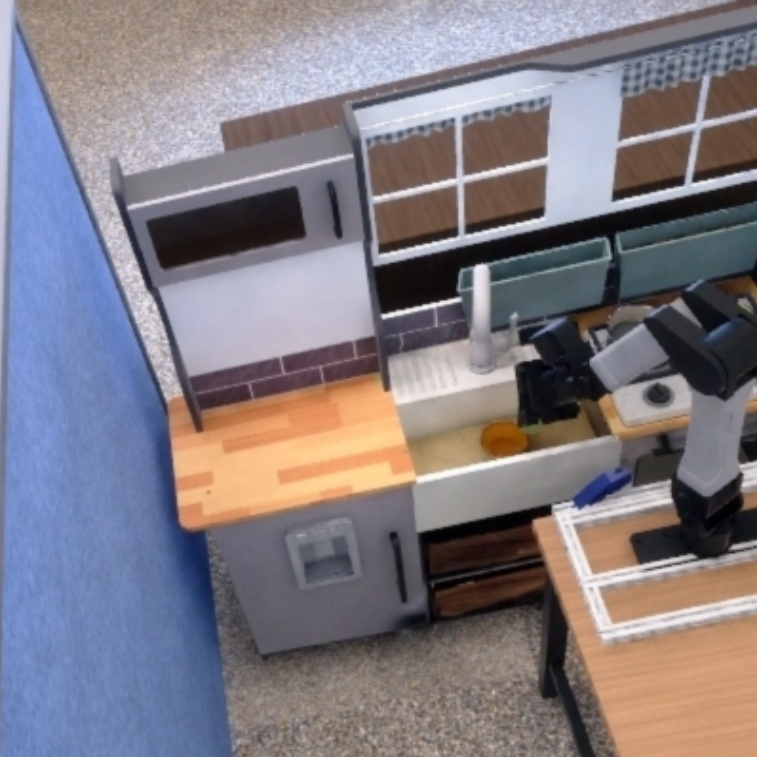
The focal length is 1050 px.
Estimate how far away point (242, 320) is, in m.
1.71
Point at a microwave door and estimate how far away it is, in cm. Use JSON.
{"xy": [223, 225], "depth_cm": 150.5}
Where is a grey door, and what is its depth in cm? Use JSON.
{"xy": [295, 577], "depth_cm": 189.0}
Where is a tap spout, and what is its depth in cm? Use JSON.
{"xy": [480, 350], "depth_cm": 161.5}
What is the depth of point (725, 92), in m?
1.91
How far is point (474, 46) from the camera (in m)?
3.29
